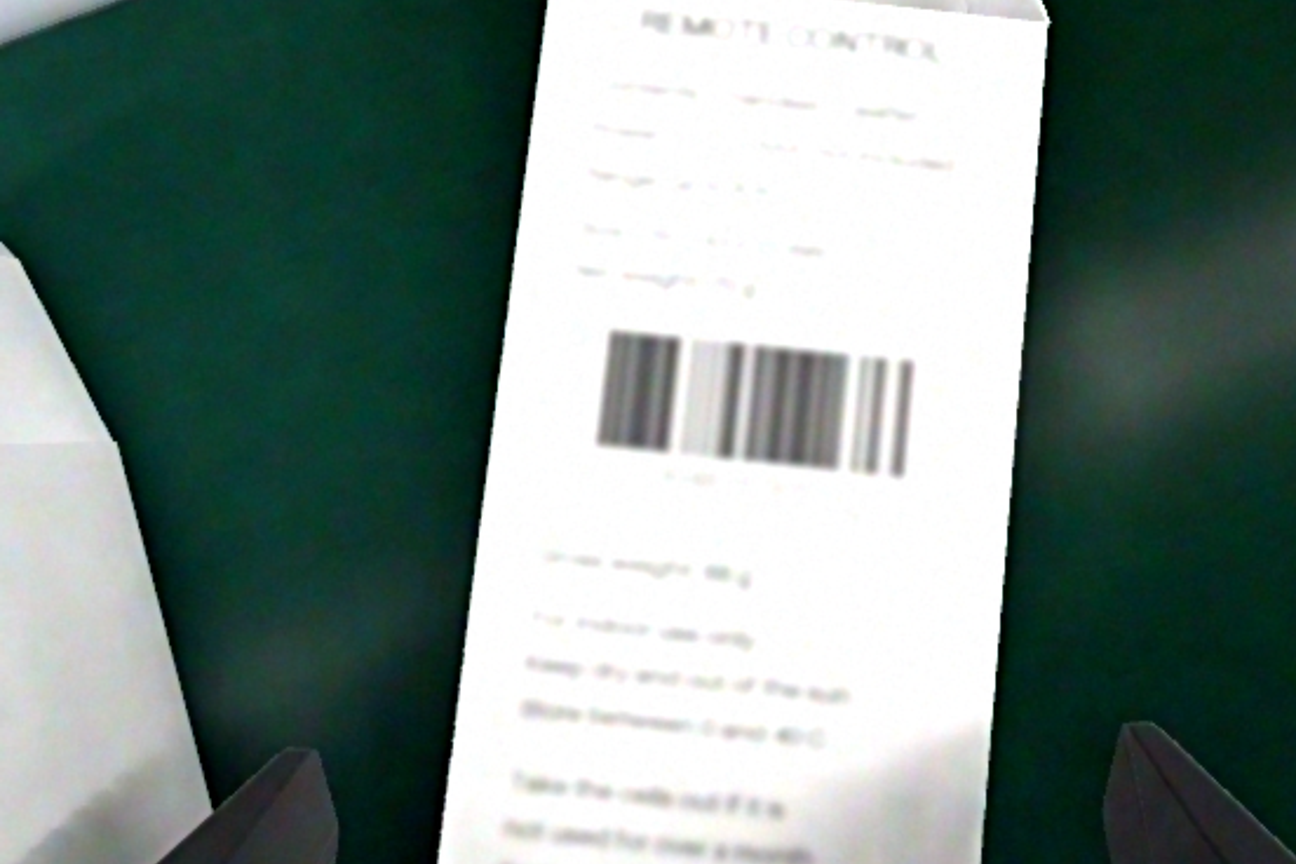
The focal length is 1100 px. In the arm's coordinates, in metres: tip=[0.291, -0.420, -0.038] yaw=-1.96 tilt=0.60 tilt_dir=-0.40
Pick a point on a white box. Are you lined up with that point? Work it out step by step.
White box: at (658, 773)
Going straight down, the gripper lands at: (720, 740)
Offset right in the image ~ -0.007 m
Offset up in the image ~ -0.003 m
Image right, in the arm's axes = (cos(yaw), sin(yaw)) = (cos(-1.96), sin(-1.96)) = (-0.379, -0.925)
Image up, in the arm's axes = (-sin(yaw), cos(yaw)) = (0.925, -0.379)
Move = offset right * image right + offset up * image up = -0.007 * (-0.379, -0.925) + (-0.003) * (0.925, -0.379) = (0.000, 0.008) m
Target = tip + move = (0.291, -0.420) + (0.000, 0.008) = (0.291, -0.412) m
Distance to move = sqrt(0.000**2 + 0.008**2) = 0.008 m
Lined up (within 0.02 m)? 0.008 < 0.02, so yes
